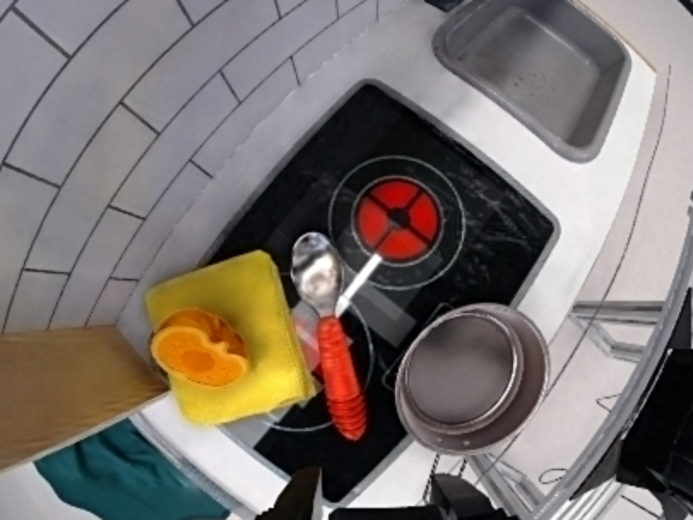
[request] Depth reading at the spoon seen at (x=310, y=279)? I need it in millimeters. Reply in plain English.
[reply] About 199 mm.
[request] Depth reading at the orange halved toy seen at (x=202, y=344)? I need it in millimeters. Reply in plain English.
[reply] About 156 mm.
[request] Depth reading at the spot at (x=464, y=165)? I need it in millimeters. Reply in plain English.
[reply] About 205 mm.
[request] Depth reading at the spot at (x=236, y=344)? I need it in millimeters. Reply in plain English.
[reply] About 171 mm.
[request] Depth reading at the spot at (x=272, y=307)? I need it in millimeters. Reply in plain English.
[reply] About 193 mm.
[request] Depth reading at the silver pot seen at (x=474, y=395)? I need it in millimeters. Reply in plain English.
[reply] About 186 mm.
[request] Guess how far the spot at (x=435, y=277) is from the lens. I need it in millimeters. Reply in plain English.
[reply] 198 mm, roughly.
